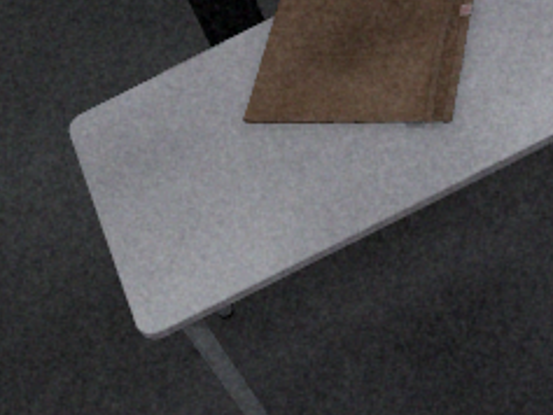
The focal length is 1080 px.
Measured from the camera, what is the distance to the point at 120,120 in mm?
2221

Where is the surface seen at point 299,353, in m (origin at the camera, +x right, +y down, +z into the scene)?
(0.058, 0.366, 2.714)

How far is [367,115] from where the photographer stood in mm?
2025

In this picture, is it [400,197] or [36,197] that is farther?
[36,197]

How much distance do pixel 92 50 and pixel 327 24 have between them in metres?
1.567

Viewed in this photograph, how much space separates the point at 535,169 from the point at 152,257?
1.247 m

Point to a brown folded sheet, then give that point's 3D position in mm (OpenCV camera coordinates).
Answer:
(400,59), at (238, -285, 2081)

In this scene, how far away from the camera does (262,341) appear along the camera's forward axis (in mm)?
2764

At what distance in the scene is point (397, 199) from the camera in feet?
6.253

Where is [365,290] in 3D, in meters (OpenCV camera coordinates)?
(0.226, 0.211, 2.765)

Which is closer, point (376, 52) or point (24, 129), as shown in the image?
point (376, 52)

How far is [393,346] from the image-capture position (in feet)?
8.704

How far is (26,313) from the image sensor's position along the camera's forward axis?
9.936 ft

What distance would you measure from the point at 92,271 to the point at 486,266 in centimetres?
110.0

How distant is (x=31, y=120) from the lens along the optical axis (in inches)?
136.58

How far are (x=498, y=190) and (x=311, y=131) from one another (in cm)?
92.9

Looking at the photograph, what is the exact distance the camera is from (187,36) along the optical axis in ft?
11.437
